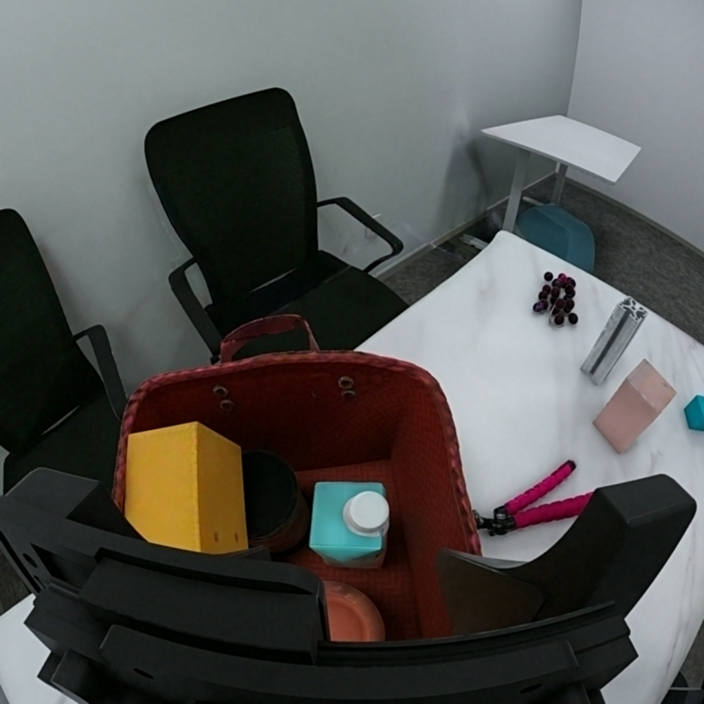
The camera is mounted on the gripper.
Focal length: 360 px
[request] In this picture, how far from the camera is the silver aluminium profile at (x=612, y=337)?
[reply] Around 0.411 m.
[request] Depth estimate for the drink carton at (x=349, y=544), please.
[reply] Around 0.229 m.
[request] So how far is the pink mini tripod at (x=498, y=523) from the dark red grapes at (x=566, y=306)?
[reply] Around 0.386 m.
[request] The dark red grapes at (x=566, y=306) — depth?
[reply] Around 0.529 m.
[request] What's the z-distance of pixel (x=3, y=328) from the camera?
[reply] Around 0.561 m.
